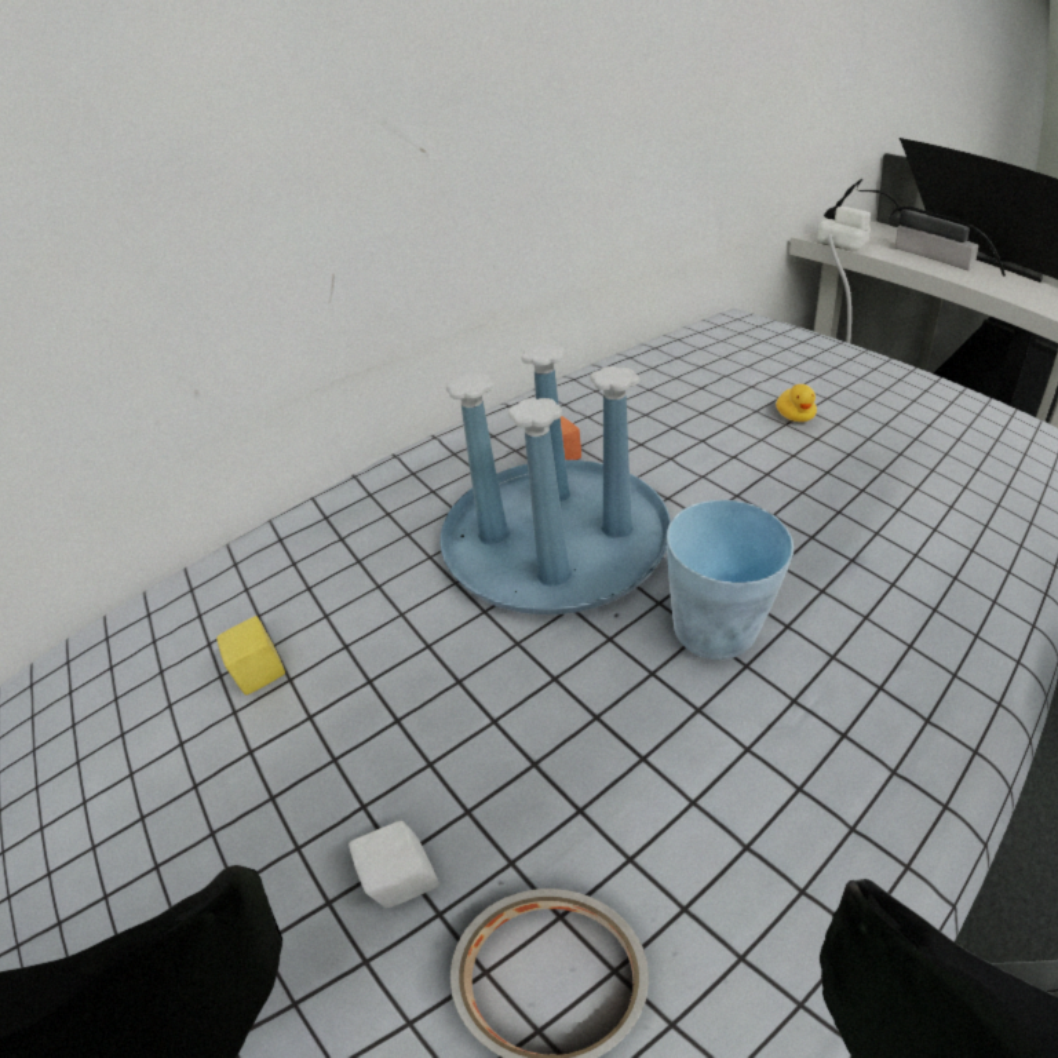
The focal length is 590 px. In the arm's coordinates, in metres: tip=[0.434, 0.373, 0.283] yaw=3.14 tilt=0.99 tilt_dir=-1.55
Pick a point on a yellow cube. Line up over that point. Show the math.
Yellow cube: pixel (256, 656)
Going straight down, the gripper lands at: (592, 1008)
Error right in the image ≈ -0.221 m
Error up in the image ≈ 0.190 m
Image right, in the arm's axes = (cos(yaw), sin(yaw)) = (cos(3.14), sin(3.14)) = (-1.000, 0.002)
Image up, in the arm's axes = (-sin(yaw), cos(yaw)) = (-0.002, -1.000)
Move = error right × image right + error up × image up = -0.221 × (-1.000, 0.002) + 0.190 × (-0.002, -1.000) = (0.221, -0.190) m
Goal = tip + move = (0.434, 0.373) + (0.221, -0.190) = (0.655, 0.183) m
Length of the move = √(0.221² + (-0.190)²) = 0.291 m
Lined up before moving (within 0.02 m)? 0.291 ≥ 0.02, so no
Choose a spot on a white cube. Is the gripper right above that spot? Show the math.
White cube: pixel (405, 872)
Going straight down, the gripper lands at: (592, 1008)
Error right in the image ≈ -0.088 m
Error up in the image ≈ 0.059 m
Image right, in the arm's axes = (cos(yaw), sin(yaw)) = (cos(3.14), sin(3.14)) = (-1.000, 0.002)
Image up, in the arm's axes = (-sin(yaw), cos(yaw)) = (-0.002, -1.000)
Move = error right × image right + error up × image up = -0.088 × (-1.000, 0.002) + 0.059 × (-0.002, -1.000) = (0.088, -0.059) m
Goal = tip + move = (0.434, 0.373) + (0.088, -0.059) = (0.522, 0.314) m
Length of the move = √(0.088² + (-0.059)²) = 0.106 m
Lined up (within 0.02 m)? 0.106 ≥ 0.02, so no
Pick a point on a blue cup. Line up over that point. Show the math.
Blue cup: pixel (719, 612)
Going straight down, the gripper lands at: (592, 1008)
Error right in the image ≈ 0.075 m
Error up in the image ≈ 0.201 m
Image right, in the arm's axes = (cos(yaw), sin(yaw)) = (cos(3.14), sin(3.14)) = (-1.000, 0.002)
Image up, in the arm's axes = (-sin(yaw), cos(yaw)) = (-0.002, -1.000)
Move = error right × image right + error up × image up = 0.075 × (-1.000, 0.002) + 0.201 × (-0.002, -1.000) = (-0.075, -0.201) m
Goal = tip + move = (0.434, 0.373) + (-0.075, -0.201) = (0.359, 0.172) m
Length of the move = √((-0.075)² + (-0.201)²) = 0.215 m
Lined up before moving (within 0.02 m)? 0.215 ≥ 0.02, so no
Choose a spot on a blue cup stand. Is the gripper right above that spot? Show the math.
Blue cup stand: pixel (533, 565)
Going straight down, the gripper lands at: (592, 1008)
Error right in the image ≈ -0.042 m
Error up in the image ≈ 0.302 m
Image right, in the arm's axes = (cos(yaw), sin(yaw)) = (cos(3.14), sin(3.14)) = (-1.000, 0.002)
Image up, in the arm's axes = (-sin(yaw), cos(yaw)) = (-0.002, -1.000)
Move = error right × image right + error up × image up = -0.042 × (-1.000, 0.002) + 0.302 × (-0.002, -1.000) = (0.041, -0.302) m
Goal = tip + move = (0.434, 0.373) + (0.041, -0.302) = (0.475, 0.071) m
Length of the move = √(0.041² + (-0.302)²) = 0.305 m
Lined up (within 0.02 m)? 0.305 ≥ 0.02, so no
